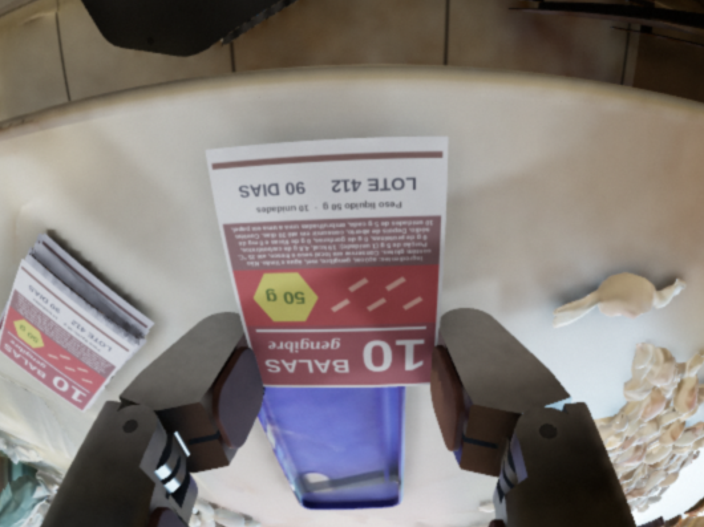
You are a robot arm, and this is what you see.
Euclidean distance point x=427, y=158 to the red label card at x=343, y=218: 29 mm
camera-to-red label card at x=343, y=218 distance: 116 mm
3D distance between point x=255, y=371 and point x=424, y=359: 60 mm
point x=424, y=359 vs point x=427, y=158 nearer: Point x=427, y=158
measured depth of point x=219, y=518: 301 mm
point x=255, y=371 distance from viewpoint: 142 mm
direct distance point x=128, y=489–point x=436, y=307: 105 mm
